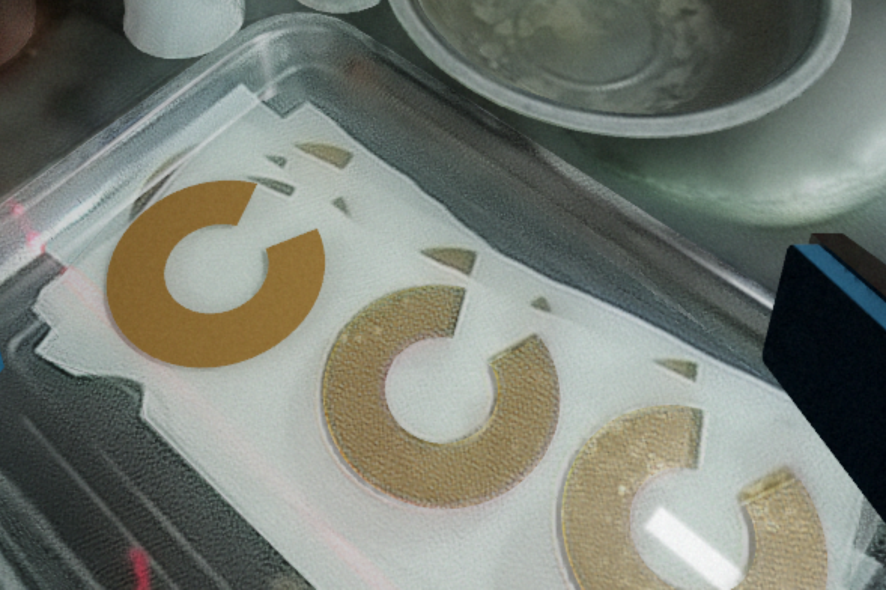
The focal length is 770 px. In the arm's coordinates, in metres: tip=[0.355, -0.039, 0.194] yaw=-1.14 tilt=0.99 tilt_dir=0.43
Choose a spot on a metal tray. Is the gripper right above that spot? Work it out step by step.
Metal tray: at (133, 510)
Going straight down, the gripper lands at: (396, 572)
Error right in the picture ~ -0.090 m
Error up in the picture ~ 0.019 m
Picture right, in the arm's axes = (cos(yaw), sin(yaw)) = (cos(-1.14), sin(-1.14)) = (0.418, -0.909)
Picture up, in the arm's axes = (-sin(yaw), cos(yaw)) = (0.909, 0.418)
Move = error right * picture right + error up * picture up = -0.090 * (0.418, -0.909) + 0.019 * (0.909, 0.418) = (-0.020, 0.090) m
New position = tip + move = (0.355, -0.039) + (-0.020, 0.090) = (0.335, 0.051) m
Distance to move = sqrt((-0.020)**2 + 0.090**2) = 0.092 m
Lined up (within 0.02 m)? 0.092 >= 0.02, so no
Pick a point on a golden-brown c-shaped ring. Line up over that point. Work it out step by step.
Golden-brown c-shaped ring: at (363, 410)
Going straight down, the gripper lands at: (396, 572)
Error right in the picture ~ -0.012 m
Error up in the picture ~ 0.054 m
Picture right, in the arm's axes = (cos(yaw), sin(yaw)) = (cos(-1.14), sin(-1.14)) = (0.418, -0.909)
Picture up, in the arm's axes = (-sin(yaw), cos(yaw)) = (0.909, 0.418)
Move = error right * picture right + error up * picture up = -0.012 * (0.418, -0.909) + 0.054 * (0.909, 0.418) = (0.044, 0.033) m
New position = tip + move = (0.355, -0.039) + (0.044, 0.033) = (0.399, -0.006) m
Distance to move = sqrt(0.044**2 + 0.033**2) = 0.055 m
Lined up before moving (within 0.02 m)? 0.055 >= 0.02, so no
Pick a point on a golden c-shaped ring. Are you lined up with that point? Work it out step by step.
Golden c-shaped ring: at (173, 342)
Going straight down, the gripper lands at: (396, 572)
Error right in the picture ~ -0.083 m
Error up in the picture ~ 0.080 m
Picture right, in the arm's axes = (cos(yaw), sin(yaw)) = (cos(-1.14), sin(-1.14)) = (0.418, -0.909)
Picture up, in the arm's axes = (-sin(yaw), cos(yaw)) = (0.909, 0.418)
Move = error right * picture right + error up * picture up = -0.083 * (0.418, -0.909) + 0.080 * (0.909, 0.418) = (0.038, 0.109) m
New position = tip + move = (0.355, -0.039) + (0.038, 0.109) = (0.393, 0.070) m
Distance to move = sqrt(0.038**2 + 0.109**2) = 0.115 m
Lined up (within 0.02 m)? 0.115 >= 0.02, so no
